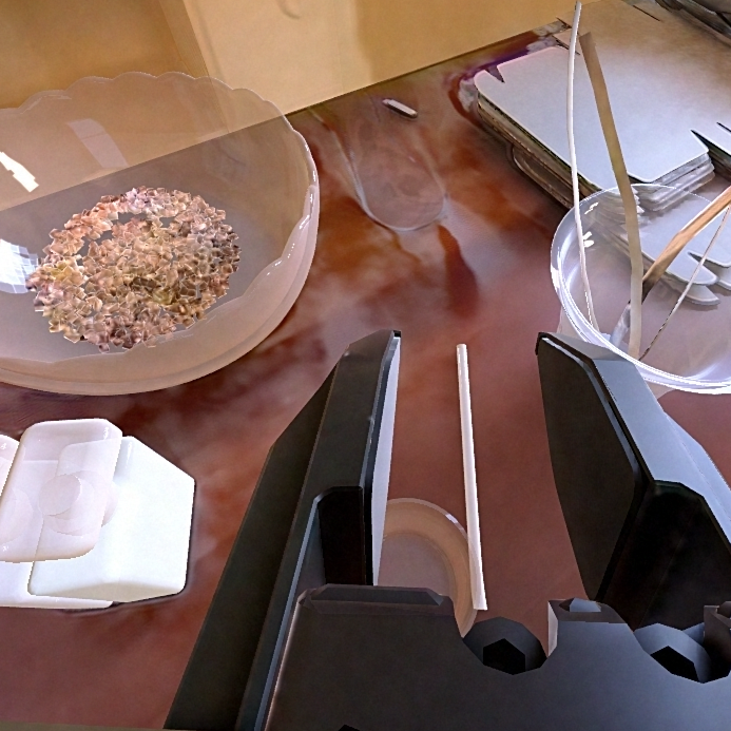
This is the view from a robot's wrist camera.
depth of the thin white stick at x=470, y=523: 8.9 in
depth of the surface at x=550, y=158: 12.1 in
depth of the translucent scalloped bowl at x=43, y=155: 11.5 in
